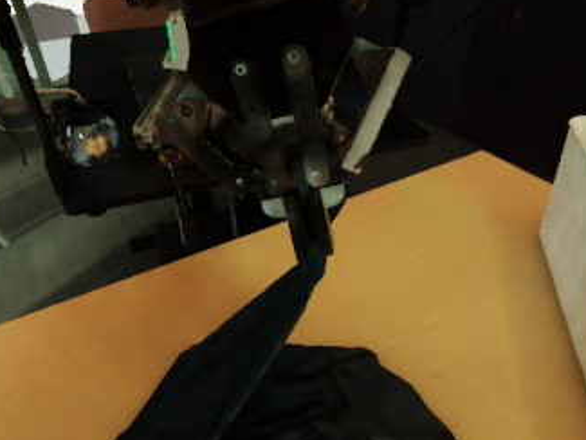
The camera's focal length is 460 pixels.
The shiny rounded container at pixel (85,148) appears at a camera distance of 72cm.
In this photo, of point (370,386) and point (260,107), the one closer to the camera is point (260,107).
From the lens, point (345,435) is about 39cm away.
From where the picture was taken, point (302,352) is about 46cm away.
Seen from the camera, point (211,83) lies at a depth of 23cm.
